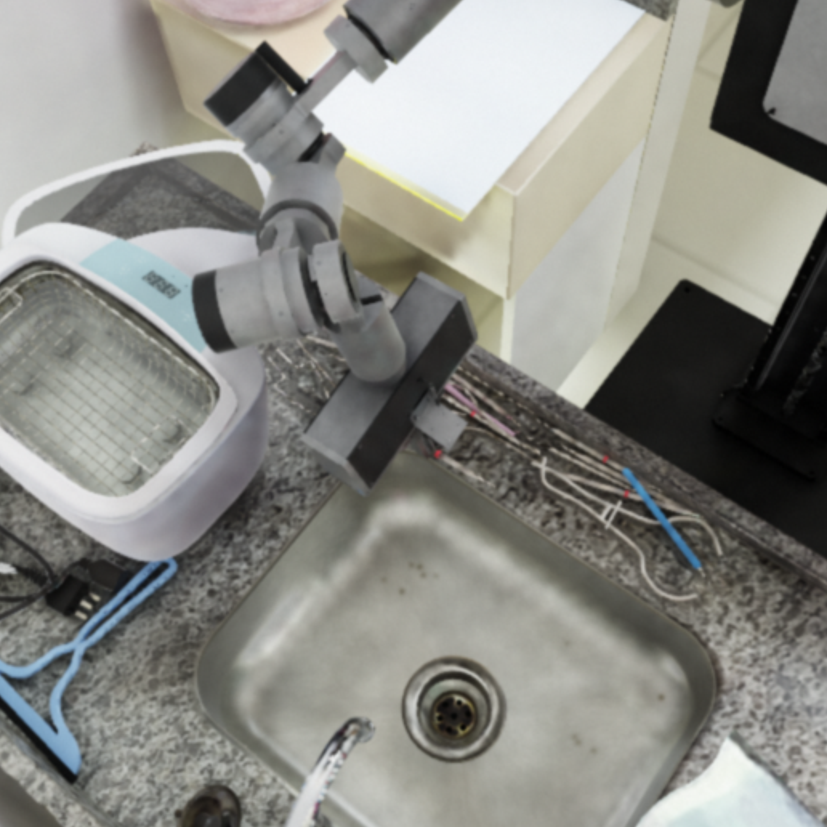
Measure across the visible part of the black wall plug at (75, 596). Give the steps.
True size ≈ 3.5 cm
Edge pixels: (58, 613), (88, 585)
Size in the image = √((88 − 58)² + (613 − 585)²) = 41 px
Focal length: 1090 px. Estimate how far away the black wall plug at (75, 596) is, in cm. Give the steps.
Depth = focal length × true size / size in the image = 1090 × 3.5 / 41 = 93.0 cm
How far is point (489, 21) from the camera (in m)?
1.400
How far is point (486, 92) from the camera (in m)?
1.344
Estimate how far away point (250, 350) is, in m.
0.909
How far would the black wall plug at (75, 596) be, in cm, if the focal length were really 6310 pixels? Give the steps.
Depth = focal length × true size / size in the image = 6310 × 3.5 / 41 = 538.7 cm
